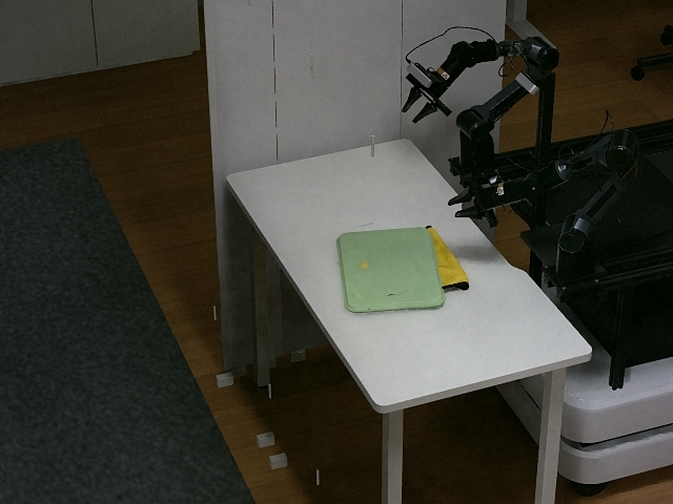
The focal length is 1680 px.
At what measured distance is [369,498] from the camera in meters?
4.86

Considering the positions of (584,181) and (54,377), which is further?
(54,377)

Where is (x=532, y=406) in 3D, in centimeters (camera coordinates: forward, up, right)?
(491.5, -45.4, 57.5)

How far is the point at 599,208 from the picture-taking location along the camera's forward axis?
421.5 cm

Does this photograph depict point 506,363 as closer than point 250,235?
Yes

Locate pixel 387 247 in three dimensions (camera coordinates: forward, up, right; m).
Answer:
(4.554, 0.013, 0.138)

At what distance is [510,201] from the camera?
13.992ft

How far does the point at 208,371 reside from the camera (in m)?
5.36

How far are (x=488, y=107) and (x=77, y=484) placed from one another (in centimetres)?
162.0

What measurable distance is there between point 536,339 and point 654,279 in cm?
40.7

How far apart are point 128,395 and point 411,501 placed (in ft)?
3.27

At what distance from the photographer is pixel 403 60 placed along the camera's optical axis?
4976 mm

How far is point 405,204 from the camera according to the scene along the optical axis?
4.78 meters

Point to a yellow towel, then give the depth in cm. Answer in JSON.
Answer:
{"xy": [451, 270], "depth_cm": 445.8}

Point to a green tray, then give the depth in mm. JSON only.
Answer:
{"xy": [411, 252], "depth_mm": 4528}

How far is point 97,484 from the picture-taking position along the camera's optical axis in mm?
4905

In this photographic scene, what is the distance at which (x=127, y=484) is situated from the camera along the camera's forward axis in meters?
4.90

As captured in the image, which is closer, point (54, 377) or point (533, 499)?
point (533, 499)

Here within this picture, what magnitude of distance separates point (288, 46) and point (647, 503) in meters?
1.67
